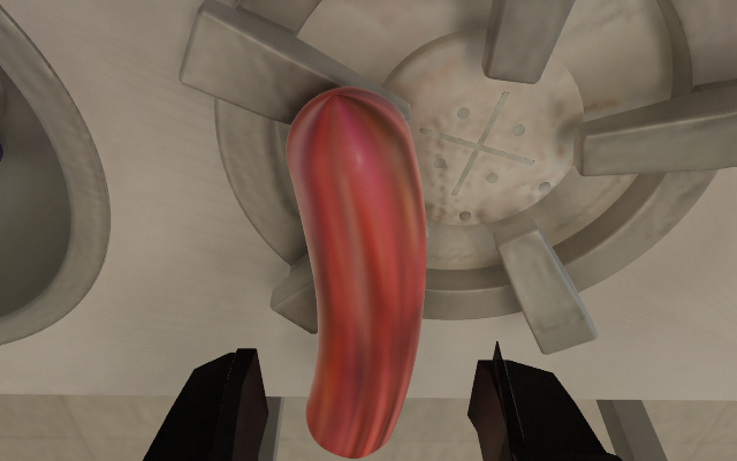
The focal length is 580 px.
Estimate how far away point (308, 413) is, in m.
0.162
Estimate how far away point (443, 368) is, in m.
0.217
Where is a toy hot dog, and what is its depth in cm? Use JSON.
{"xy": [379, 264], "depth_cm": 11.6}
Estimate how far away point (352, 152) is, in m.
0.103
